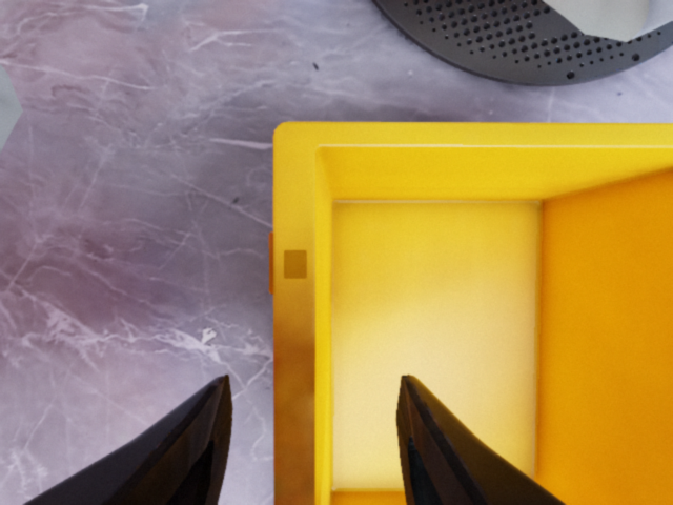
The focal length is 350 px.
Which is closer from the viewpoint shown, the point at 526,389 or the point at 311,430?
the point at 311,430

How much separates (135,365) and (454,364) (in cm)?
15.0

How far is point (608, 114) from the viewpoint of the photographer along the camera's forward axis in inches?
6.39

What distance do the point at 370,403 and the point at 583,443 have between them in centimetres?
8.3

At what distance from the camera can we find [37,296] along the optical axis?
0.540ft

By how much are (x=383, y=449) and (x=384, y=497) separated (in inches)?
0.81

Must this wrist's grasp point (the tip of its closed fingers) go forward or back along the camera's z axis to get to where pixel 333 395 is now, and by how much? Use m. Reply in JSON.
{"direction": "forward", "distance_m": 0.065}

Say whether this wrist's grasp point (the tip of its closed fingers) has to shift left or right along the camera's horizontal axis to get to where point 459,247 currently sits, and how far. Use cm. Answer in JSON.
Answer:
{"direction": "right", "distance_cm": 6.1}

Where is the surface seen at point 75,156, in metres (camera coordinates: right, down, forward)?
(-0.120, -0.044, 0.162)

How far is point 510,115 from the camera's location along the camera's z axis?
16.2 cm

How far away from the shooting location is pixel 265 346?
16.6 centimetres

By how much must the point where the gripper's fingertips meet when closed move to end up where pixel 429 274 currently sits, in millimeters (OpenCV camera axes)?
(48, -30, 63)

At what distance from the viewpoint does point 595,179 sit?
11.6 centimetres

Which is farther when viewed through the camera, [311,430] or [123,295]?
[123,295]

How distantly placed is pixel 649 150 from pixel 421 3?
0.117 m

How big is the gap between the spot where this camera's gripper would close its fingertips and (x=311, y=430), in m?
0.013

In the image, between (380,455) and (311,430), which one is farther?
(380,455)

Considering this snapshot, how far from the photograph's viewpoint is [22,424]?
0.548ft

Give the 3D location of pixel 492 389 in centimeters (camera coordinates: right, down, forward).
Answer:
(7.2, 6.3, 16.2)

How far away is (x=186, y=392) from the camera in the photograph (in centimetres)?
16.7

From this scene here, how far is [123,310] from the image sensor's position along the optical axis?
6.49 inches

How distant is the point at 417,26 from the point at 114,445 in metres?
0.240

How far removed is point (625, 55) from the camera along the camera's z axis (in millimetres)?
156

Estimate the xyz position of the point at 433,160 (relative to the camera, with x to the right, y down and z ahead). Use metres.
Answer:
(0.026, -0.025, 0.094)

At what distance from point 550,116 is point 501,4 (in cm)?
5.4
